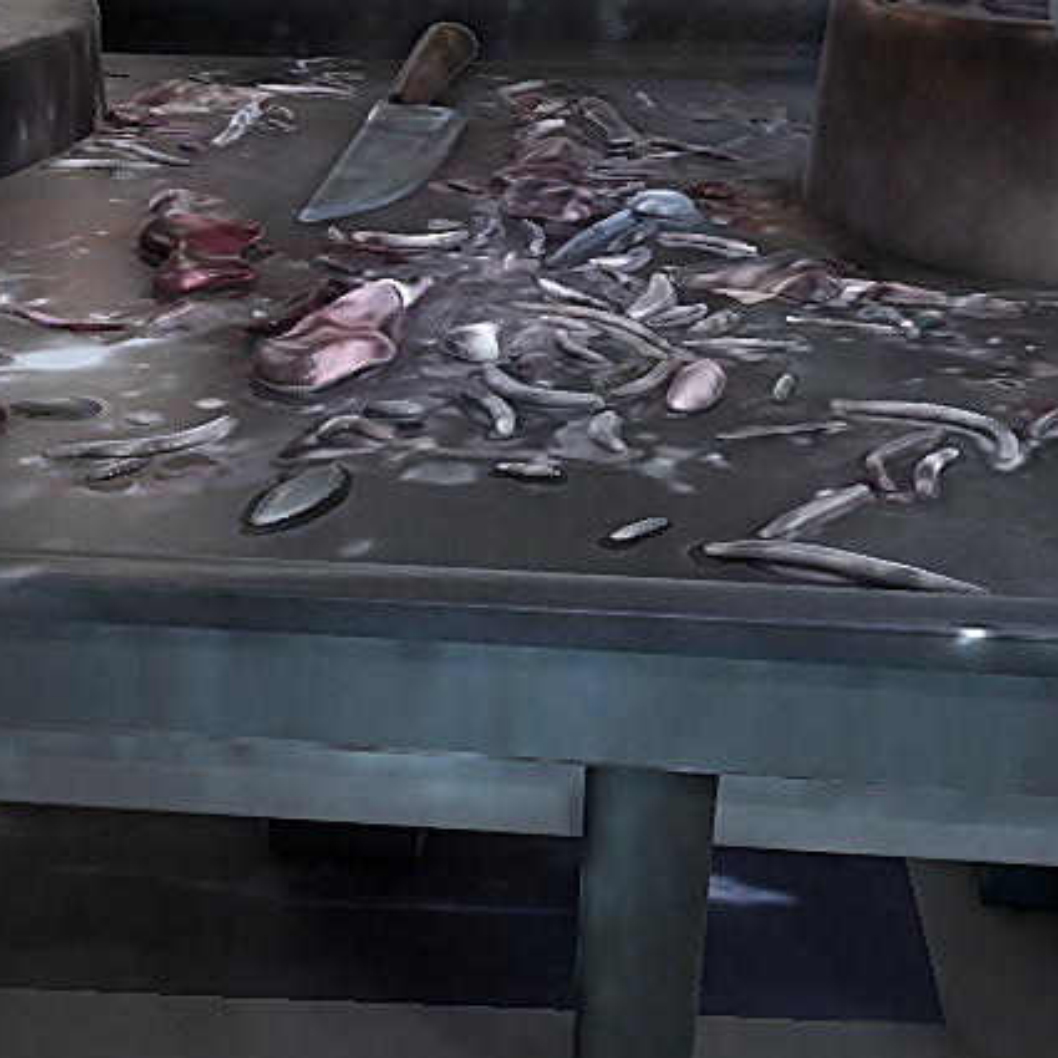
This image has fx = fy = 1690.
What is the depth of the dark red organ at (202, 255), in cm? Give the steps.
True span ≈ 5.7 cm
Edge pixels: (142, 261), (273, 250)
Apparent span = √((273 − 142)² + (261 − 250)²) = 131 px
Depth = focal length × true span / apparent span = 1690 × 5.7 / 131 = 73.5 cm
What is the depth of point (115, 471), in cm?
53.5
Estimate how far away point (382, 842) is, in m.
1.54
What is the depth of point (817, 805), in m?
0.46
